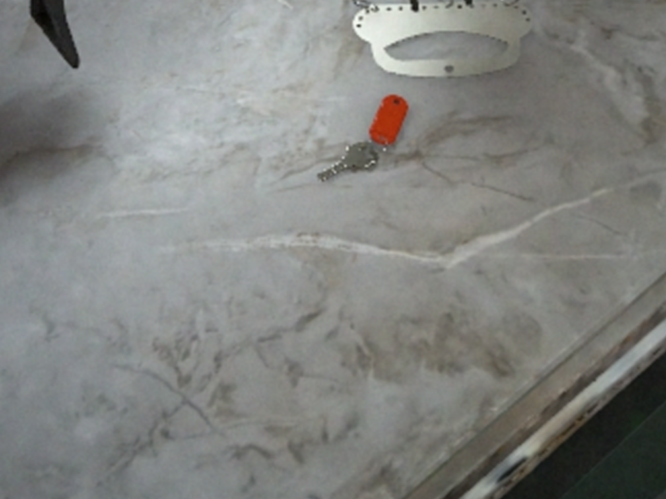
1. How far is point column 345, row 462 from where the picture was taken? Report lengths in metres. A rough figure will do. Answer in JSON.
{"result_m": 0.87}
2. Work out how far the grey key holder seen at column 405, row 23 is from the camera's viewpoint. Report lengths in metres. A rough figure will do. Answer in JSON.
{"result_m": 1.07}
3. Along the viewing direction, how far away is point column 110, row 110? Report lengths in metres. A rough figure will do. Answer in JSON.
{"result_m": 1.04}
4. What depth does the camera see point column 491, row 355 at? Report lengths in metres. A rough figure will do. Answer in JSON.
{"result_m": 0.91}
5. What is the distance between the camera and point column 378, row 345? Report lengths in metres. A rough figure will do. Answer in JSON.
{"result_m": 0.91}
6. How far does the camera sit from point column 135, row 238? Report lengths in metres. A rough figure will do. Answer in JSON.
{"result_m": 0.97}
